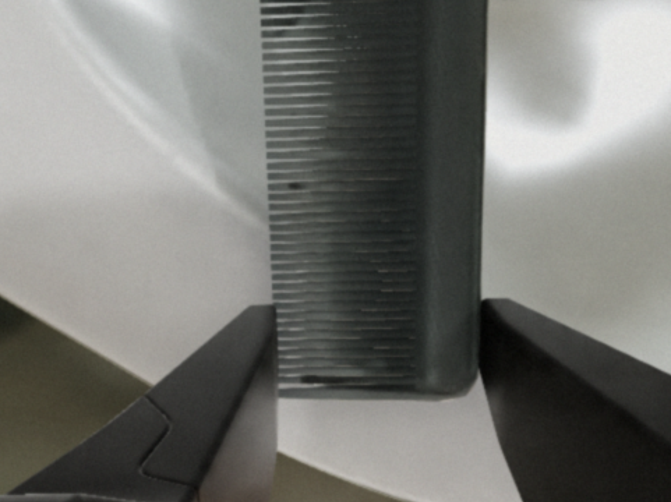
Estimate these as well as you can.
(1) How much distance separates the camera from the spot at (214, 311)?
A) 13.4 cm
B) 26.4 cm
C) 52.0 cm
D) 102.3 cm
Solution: A
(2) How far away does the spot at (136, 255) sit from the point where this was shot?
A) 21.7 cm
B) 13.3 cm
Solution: B
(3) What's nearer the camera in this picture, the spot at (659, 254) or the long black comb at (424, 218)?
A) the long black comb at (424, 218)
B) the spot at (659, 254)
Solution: A
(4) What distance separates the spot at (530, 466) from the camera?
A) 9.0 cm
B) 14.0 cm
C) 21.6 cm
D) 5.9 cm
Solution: A
